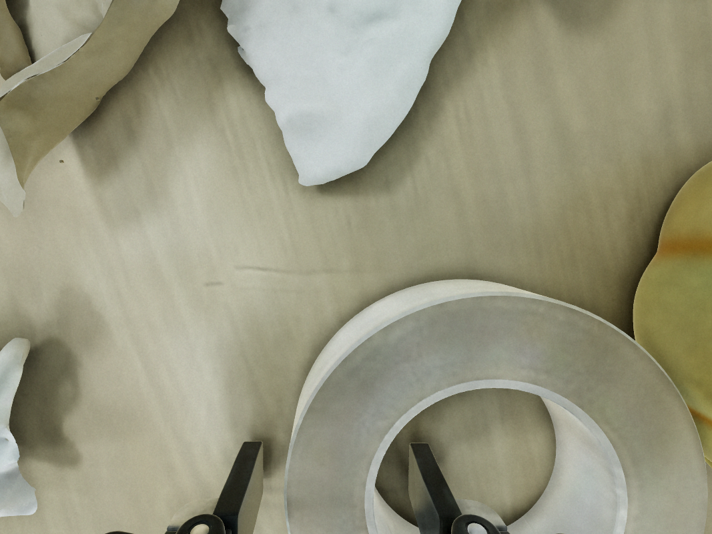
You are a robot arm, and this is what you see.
> Which sits in front relative to the camera, the spot at (422, 270) or the spot at (435, 485)?
the spot at (435, 485)
> Distance between the large tape roll @ (616, 389) and the brown paper @ (76, 35) please
(Unit: centimeters)
~19.8 centimeters
> Let me check the distance from the spot at (185, 448) to the spot at (435, 485). (Unit: centimeters)
~9.4 centimeters
> What's the length of the vector from the spot at (307, 71) to the spot at (121, 35)? (Unit: centimeters)
~5.3 centimeters
